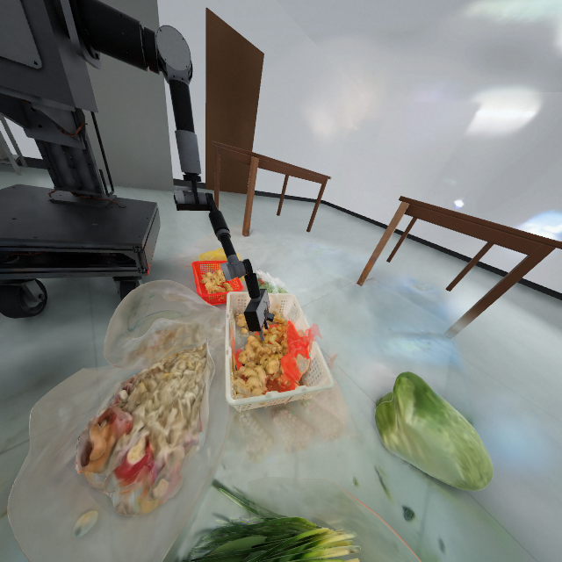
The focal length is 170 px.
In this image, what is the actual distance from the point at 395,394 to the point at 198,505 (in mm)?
665

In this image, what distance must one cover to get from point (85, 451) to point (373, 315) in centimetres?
140.8

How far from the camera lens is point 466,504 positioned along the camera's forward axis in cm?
53.7

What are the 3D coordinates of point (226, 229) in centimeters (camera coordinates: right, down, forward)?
(-19.4, -18.2, 61.0)

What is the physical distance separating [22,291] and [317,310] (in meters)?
1.29

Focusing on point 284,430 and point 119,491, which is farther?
point 284,430

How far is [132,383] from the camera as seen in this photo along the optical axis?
0.56 m

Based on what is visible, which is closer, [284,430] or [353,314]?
[284,430]

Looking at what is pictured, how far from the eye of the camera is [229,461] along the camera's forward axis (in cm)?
48.9

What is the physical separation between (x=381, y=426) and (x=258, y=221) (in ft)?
7.62

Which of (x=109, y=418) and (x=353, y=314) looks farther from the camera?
(x=353, y=314)

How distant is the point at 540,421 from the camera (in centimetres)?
85.0

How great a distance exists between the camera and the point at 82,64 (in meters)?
0.51

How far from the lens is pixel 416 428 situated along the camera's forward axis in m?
0.53

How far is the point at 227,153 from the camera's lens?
172.8 cm

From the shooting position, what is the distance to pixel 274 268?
1.45 m

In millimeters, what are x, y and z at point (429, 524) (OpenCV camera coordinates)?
(418, 685, 484)
